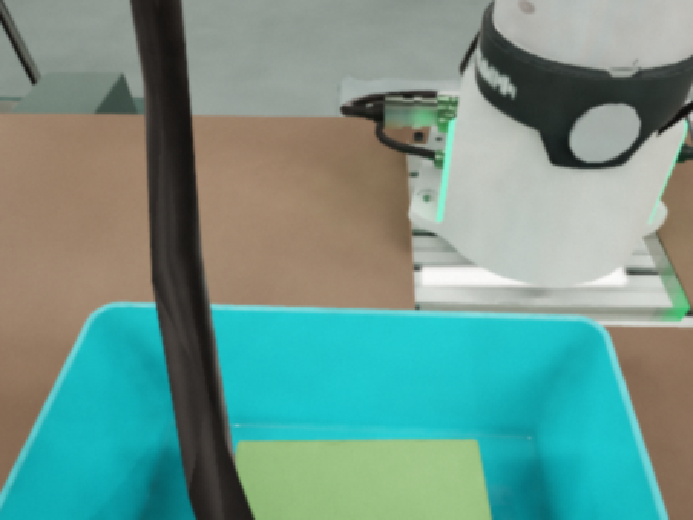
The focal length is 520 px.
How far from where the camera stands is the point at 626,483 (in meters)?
0.20

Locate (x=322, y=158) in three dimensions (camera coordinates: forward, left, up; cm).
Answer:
(51.3, 2.3, 9.7)

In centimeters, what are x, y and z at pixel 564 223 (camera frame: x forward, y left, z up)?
(31.7, -13.3, 2.2)

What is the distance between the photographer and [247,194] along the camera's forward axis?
0.48 metres

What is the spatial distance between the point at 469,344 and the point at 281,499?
15.6cm

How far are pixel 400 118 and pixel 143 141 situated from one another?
0.29 meters

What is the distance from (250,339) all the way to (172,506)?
0.11m

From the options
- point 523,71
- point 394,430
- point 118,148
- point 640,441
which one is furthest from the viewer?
point 118,148

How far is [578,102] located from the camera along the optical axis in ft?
0.87

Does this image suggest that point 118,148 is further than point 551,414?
Yes

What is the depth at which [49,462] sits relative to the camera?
212mm

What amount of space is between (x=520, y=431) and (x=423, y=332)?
10.7cm

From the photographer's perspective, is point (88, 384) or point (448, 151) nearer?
point (88, 384)

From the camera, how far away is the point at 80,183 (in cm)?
49.9

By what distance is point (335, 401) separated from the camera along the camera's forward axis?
0.960ft

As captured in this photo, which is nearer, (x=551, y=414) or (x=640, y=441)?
(x=640, y=441)

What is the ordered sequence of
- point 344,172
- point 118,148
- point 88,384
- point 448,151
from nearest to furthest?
point 88,384
point 448,151
point 344,172
point 118,148

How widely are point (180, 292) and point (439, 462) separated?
99mm

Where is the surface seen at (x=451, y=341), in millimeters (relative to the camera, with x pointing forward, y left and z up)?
(252, -52, -40)

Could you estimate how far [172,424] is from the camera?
0.32 metres

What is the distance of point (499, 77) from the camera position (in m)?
0.29

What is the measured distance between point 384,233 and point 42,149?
0.37m

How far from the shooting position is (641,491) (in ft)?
0.61
